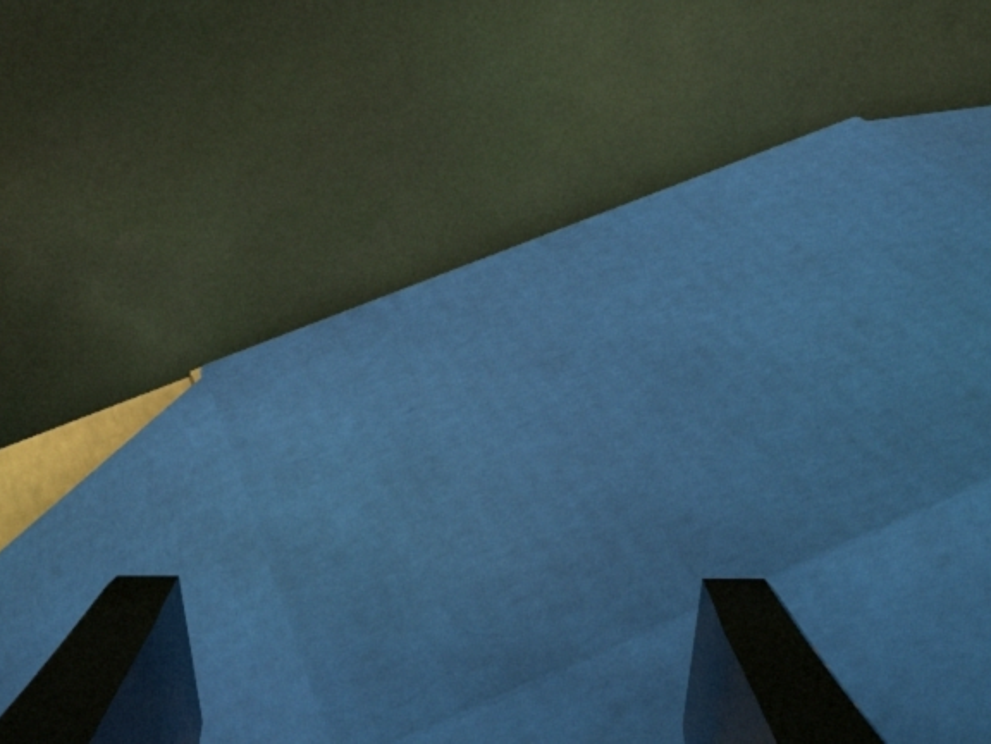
> left/right distance from the fingertips to point (425,133)
Report lengths in centimetres. Reply in plain English.
It comes to 0.8 cm left.
> Give the along-axis distance from the fingertip plane to point (379,345). Report lengths in centimetres. Reply in plain English.
15.1 cm more.
> can u tell if point (379,345) is left or right of gripper
Reply in plain English.
Hmm, left.
> Report the distance point (425,133) lies ahead of the fingertips along the gripper's heading. Report lengths in centimetres. Reply in plain English.
I'd say 21.3 cm.
